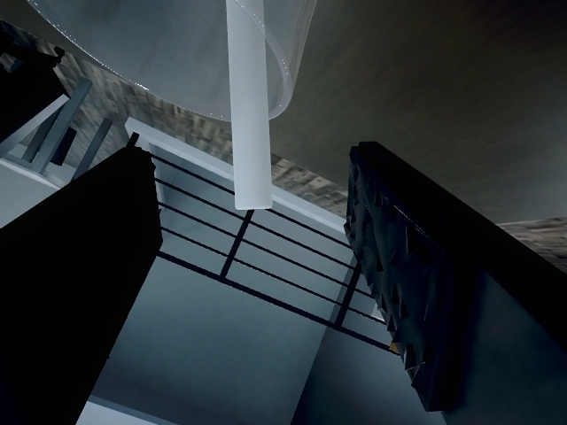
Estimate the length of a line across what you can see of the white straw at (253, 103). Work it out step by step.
Real span ≈ 1.1 cm
Opposite edges: (231, 105), (267, 103)
Apparent span = √((267 − 231)² + (105 − 103)²) = 36 px
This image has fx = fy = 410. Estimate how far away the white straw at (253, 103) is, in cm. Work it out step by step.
Distance = focal length × real span ÷ apparent span = 410 × 1.1 ÷ 36 = 12.5 cm
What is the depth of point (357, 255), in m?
0.083
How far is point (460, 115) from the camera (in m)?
0.266
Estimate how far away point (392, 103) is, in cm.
28.3
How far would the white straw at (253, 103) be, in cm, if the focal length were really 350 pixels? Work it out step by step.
Distance = focal length × real span ÷ apparent span = 350 × 1.1 ÷ 36 = 10.7 cm
